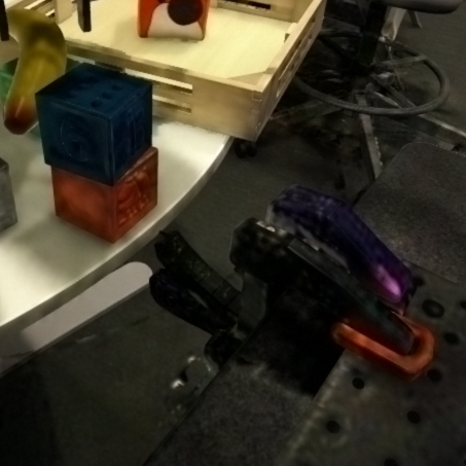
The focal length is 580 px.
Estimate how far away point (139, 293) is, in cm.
130.6
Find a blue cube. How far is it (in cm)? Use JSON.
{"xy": [84, 106], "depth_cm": 35.5}
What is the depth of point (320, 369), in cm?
27.8
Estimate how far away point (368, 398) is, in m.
0.253
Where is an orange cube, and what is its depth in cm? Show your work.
Pixel: (85, 213)
Endpoints: (55, 209), (157, 190)
Span in pixels = √((157 − 55)² + (209 − 190)²) = 104 px
Actual span ≈ 7.5 cm
Distance from the camera = focal length × actual span ÷ span in pixels = 580 × 7.5 ÷ 104 = 41.8 cm
